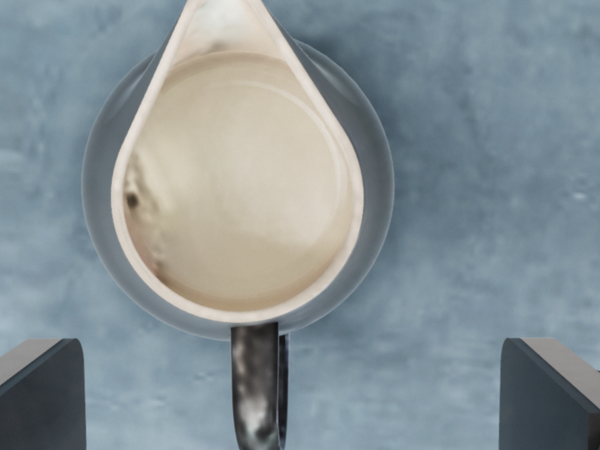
<question>Find the depth of point (487, 58). Reply in plain English.</question>
<answer>The camera is separated from point (487, 58) by 10.5 inches.</answer>
<question>Looking at this photo, what's the depth of the black pitcher at (203, 168)? Reply in plain English.</question>
<answer>The z-distance from the camera to the black pitcher at (203, 168) is 10.2 inches.</answer>
<question>What's the straight distance from point (122, 63) over to point (539, 210)? Reply in plain English.</question>
<answer>In the real scene, point (122, 63) and point (539, 210) are separated by 5.7 inches, point to point.</answer>
<question>Camera-to-point (544, 160) range? Reply in plain English.</question>
<answer>The camera sees point (544, 160) at a depth of 10.6 inches.</answer>
<question>i need the depth for point (122, 63)
Reply in plain English.</question>
<answer>Relative to the camera, point (122, 63) sits at a depth of 10.2 inches.</answer>
<question>Distance from camera to point (539, 210): does it exceed 5 inches?</question>
<answer>Yes</answer>
